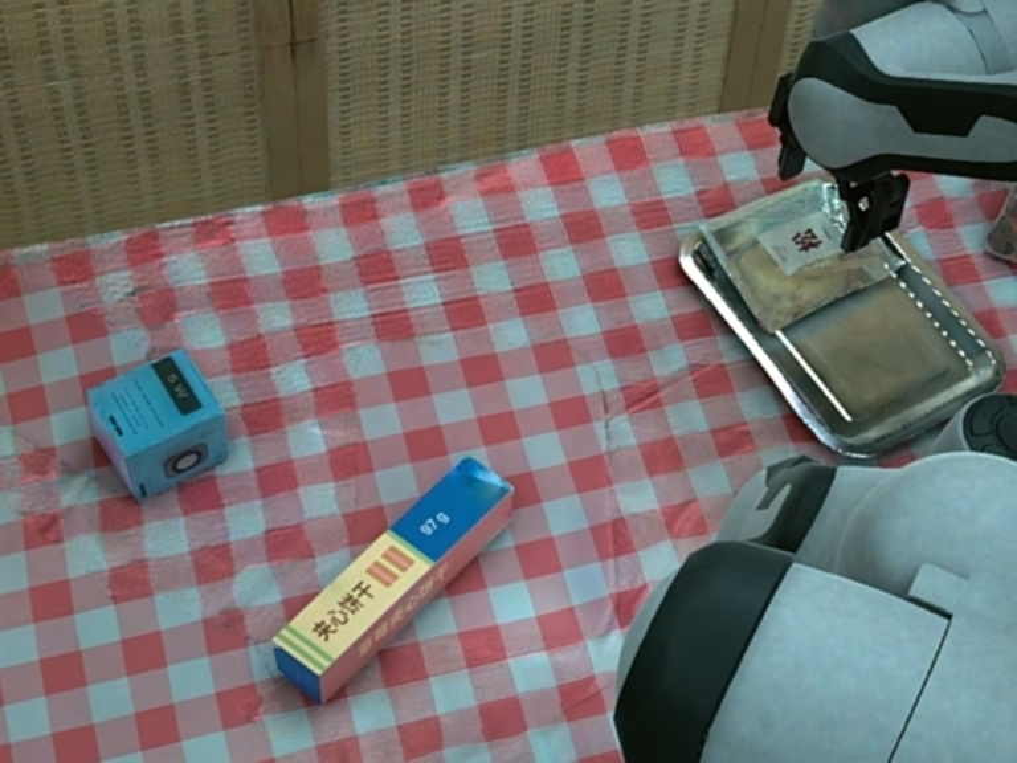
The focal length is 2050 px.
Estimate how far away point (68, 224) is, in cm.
216.9
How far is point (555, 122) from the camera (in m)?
2.261
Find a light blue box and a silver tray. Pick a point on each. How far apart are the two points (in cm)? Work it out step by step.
Light blue box: at (154, 451), depth ~ 153.3 cm
Silver tray: at (919, 360), depth ~ 168.8 cm
Gap in the image plane ~ 60.9 cm
Depth gap = 168.8 - 153.3 = 15.5 cm
Total distance = sqrt(gap in the image plane**2 + depth gap**2) = sqrt(60.9**2 + 15.5**2) = 62.8 cm
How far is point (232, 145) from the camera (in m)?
2.139
